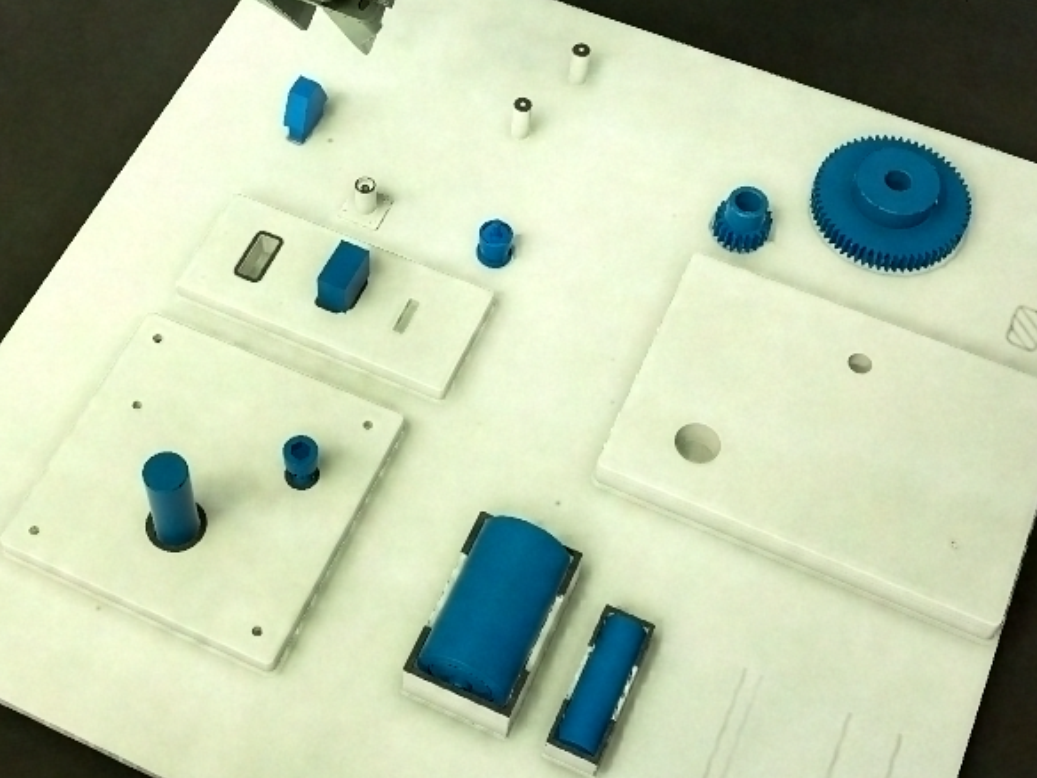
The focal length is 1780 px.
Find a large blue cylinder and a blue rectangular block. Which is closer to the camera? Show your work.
Large blue cylinder: at (517, 551), depth ≈ 61.1 cm
Blue rectangular block: at (343, 269), depth ≈ 68.7 cm
Depths: 61.1 < 68.7
Closer: large blue cylinder
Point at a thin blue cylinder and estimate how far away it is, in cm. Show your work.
Pixel: (625, 638)
Opposite edges: (574, 747), (630, 618)
Apparent size = √((630 − 574)² + (747 − 618)²) = 141 px
Real size ≈ 5.0 cm
Depth = focal length × real size ÷ apparent size = 1780 × 5.0 ÷ 141 = 63.1 cm
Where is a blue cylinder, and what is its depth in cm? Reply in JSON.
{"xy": [166, 489], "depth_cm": 60.8}
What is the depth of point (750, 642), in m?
0.63
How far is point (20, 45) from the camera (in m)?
0.80
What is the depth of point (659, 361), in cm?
67.6
